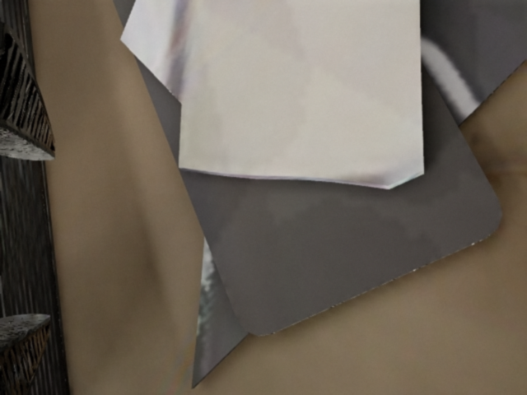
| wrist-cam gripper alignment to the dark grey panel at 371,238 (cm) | right: 11 / down: 0 |
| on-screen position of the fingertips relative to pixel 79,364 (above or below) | above |
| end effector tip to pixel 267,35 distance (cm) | 13 |
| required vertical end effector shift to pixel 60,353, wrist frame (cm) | down: 5 |
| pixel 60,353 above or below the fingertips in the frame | below |
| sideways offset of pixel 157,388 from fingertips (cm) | right: 2 |
